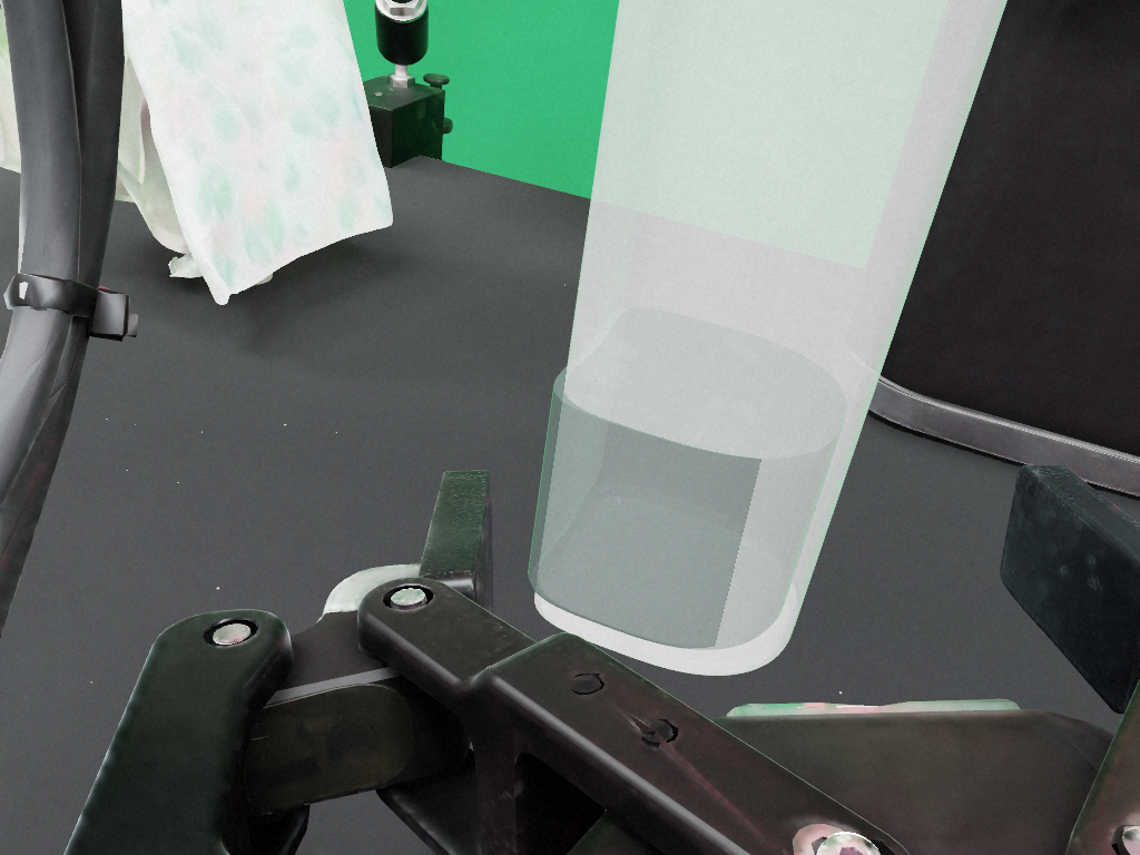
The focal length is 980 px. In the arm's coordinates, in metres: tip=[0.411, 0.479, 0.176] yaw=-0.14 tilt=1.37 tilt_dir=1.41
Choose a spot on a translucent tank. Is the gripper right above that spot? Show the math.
Translucent tank: at (704, 498)
Going straight down, the gripper lands at: (637, 851)
Error right in the image ≈ 0.011 m
Error up in the image ≈ 0.056 m
Image right, in the arm's axes = (cos(yaw), sin(yaw)) = (cos(-0.14), sin(-0.14)) = (0.990, -0.140)
Image up, in the arm's axes = (-sin(yaw), cos(yaw)) = (0.140, 0.990)
Move = error right × image right + error up × image up = 0.011 × (0.990, -0.140) + 0.056 × (0.140, 0.990) = (0.019, 0.054) m
Target = tip + move = (0.411, 0.479) + (0.019, 0.054) = (0.430, 0.533) m
Distance to move = √(0.019² + 0.054²) = 0.057 m
Lined up (within 0.02 m)? 0.057 ≥ 0.02, so no
